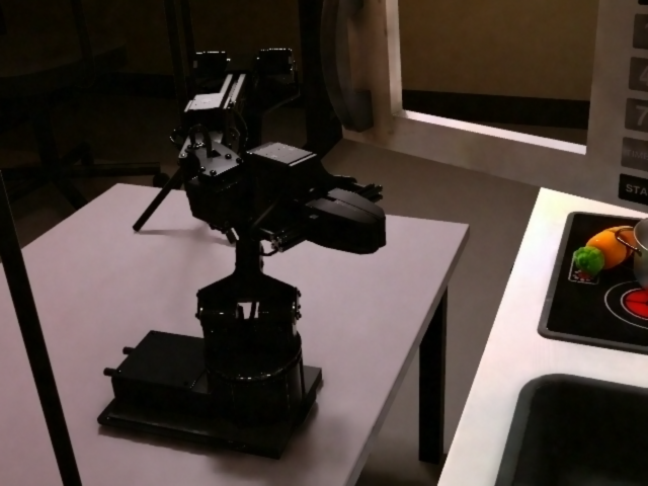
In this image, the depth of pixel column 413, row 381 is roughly 1576 mm.
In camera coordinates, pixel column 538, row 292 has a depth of 809 mm.
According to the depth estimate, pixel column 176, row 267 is 1135 mm from the camera.
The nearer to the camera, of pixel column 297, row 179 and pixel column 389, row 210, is pixel column 297, row 179.
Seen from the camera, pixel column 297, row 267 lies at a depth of 1117 mm.
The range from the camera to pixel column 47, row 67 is 2006 mm.
